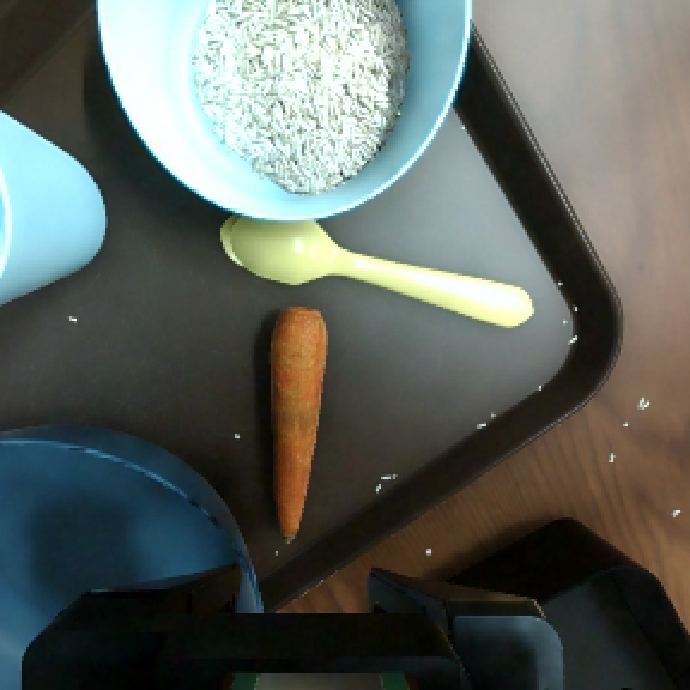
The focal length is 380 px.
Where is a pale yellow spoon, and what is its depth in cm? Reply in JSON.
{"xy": [298, 264], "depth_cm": 18.2}
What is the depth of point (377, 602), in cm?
12.5
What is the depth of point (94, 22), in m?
0.161
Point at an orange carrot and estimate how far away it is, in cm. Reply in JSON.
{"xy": [295, 367], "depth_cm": 17.7}
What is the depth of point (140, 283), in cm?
19.0
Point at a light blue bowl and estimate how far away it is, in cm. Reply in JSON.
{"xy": [173, 118], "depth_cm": 15.8}
